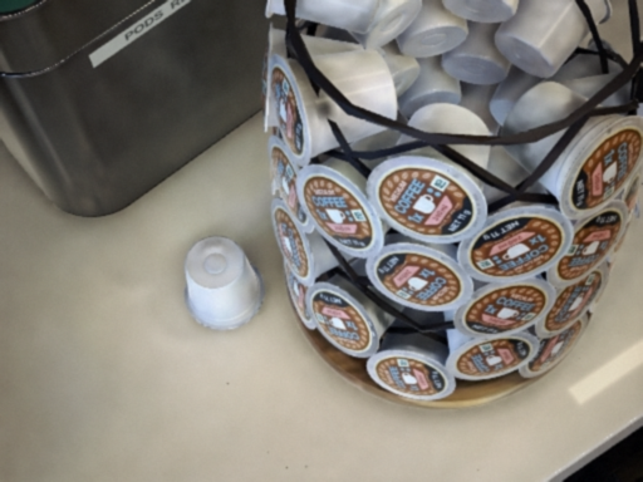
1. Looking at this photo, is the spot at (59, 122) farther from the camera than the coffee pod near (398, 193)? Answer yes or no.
Yes
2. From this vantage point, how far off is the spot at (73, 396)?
Approx. 0.680 m
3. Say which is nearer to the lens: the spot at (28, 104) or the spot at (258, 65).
The spot at (28, 104)
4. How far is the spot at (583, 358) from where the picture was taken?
Approx. 0.675 m
